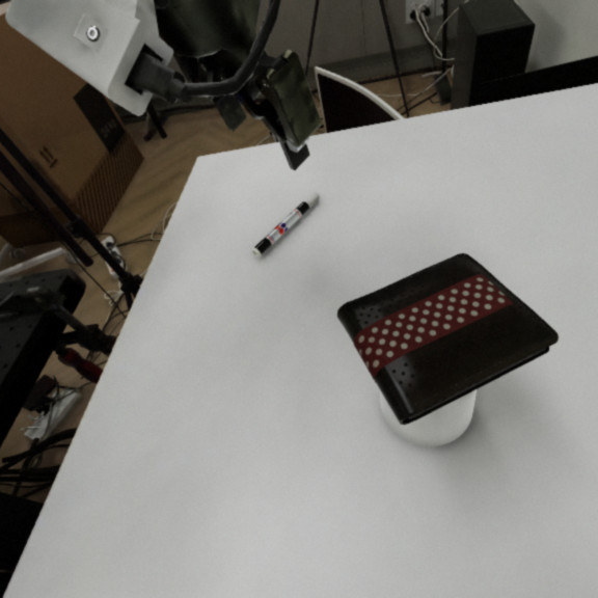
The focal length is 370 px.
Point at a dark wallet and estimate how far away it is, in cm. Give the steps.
Location: (427, 318)
Endpoints: (367, 368), (512, 293)
Span in the image = √((512 - 367)² + (368 - 293)²) = 163 px
Real span ≈ 10.7 cm
Depth = focal length · real span / span in the image = 370 · 10.7 / 163 = 24.3 cm
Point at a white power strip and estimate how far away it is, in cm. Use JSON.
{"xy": [62, 412], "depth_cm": 130.5}
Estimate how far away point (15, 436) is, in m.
1.313
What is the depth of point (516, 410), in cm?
33.4
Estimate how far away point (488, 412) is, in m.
0.338
